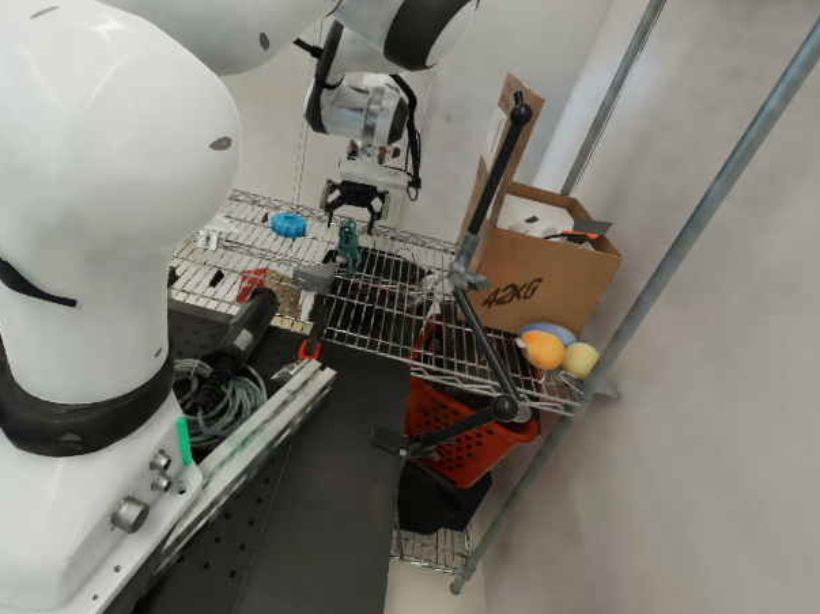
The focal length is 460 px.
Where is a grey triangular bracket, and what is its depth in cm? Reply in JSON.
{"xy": [321, 283], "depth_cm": 92.0}
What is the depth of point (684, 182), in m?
0.808
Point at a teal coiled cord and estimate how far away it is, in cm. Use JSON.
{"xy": [354, 232], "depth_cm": 107.9}
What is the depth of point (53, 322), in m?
0.283
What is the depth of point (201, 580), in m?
0.425
